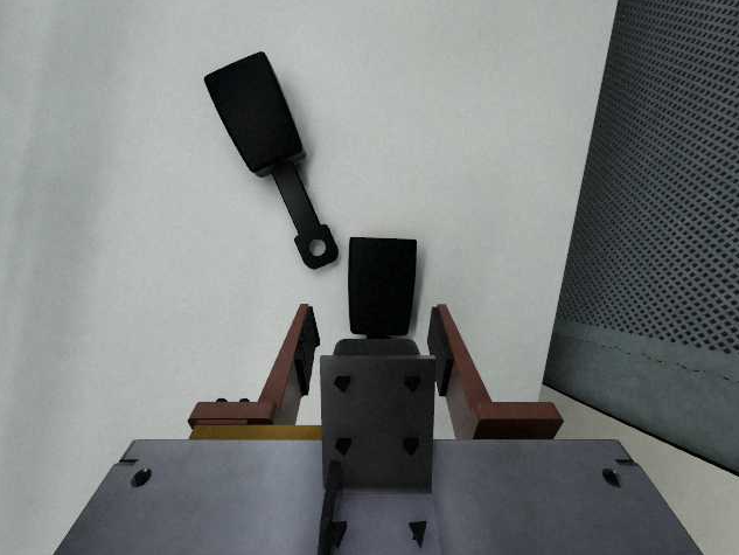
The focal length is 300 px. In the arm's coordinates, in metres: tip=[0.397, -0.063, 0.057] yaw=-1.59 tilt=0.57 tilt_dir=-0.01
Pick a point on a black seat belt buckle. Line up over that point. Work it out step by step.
Black seat belt buckle: at (381, 305)
Spot straight below the gripper: (372, 311)
Offset right in the picture ≈ 0.007 m
Offset up in the picture ≈ 0.004 m
Picture right, in the arm's axes = (cos(yaw), sin(yaw)) = (cos(-1.59), sin(-1.59)) = (-0.019, -1.000)
Picture up, in the arm's axes = (-sin(yaw), cos(yaw)) = (1.000, -0.019)
Move = offset right · picture right + offset up · picture up = 0.007 · (-0.019, -1.000) + 0.004 · (1.000, -0.019) = (0.004, -0.007) m
Goal = tip + move = (0.397, -0.063) + (0.004, -0.007) = (0.401, -0.070) m
Distance to move = √(0.004² + (-0.007)²) = 0.008 m
Lined up to begin with (within 0.02 m)? 0.008 < 0.02, so yes
